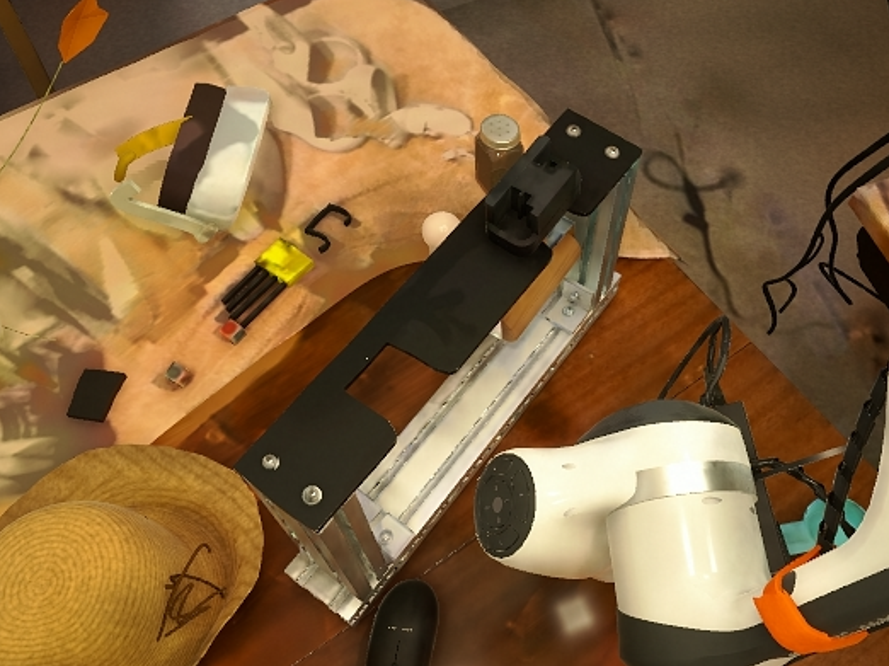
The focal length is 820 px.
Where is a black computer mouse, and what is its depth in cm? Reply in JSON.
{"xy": [395, 641], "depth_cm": 74.8}
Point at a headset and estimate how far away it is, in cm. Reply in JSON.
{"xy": [225, 143], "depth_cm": 92.5}
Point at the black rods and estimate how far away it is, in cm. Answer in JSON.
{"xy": [290, 264], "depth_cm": 95.0}
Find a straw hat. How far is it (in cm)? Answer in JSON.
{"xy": [143, 554], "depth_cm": 69.8}
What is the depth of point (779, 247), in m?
1.94
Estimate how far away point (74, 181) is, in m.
1.01
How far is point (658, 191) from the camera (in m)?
2.00
